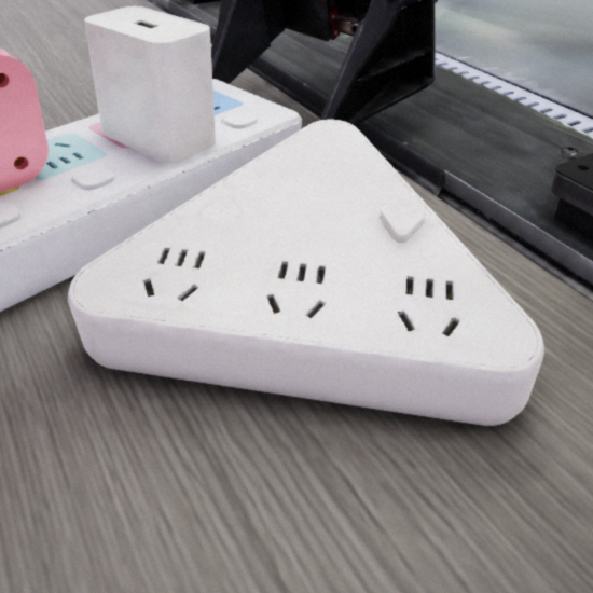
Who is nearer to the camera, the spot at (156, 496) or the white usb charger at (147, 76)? The spot at (156, 496)
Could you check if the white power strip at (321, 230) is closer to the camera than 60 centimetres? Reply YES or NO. YES
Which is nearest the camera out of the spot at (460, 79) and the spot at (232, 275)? The spot at (232, 275)
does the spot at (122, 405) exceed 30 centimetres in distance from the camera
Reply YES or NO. NO
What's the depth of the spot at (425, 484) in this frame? 19.5 centimetres
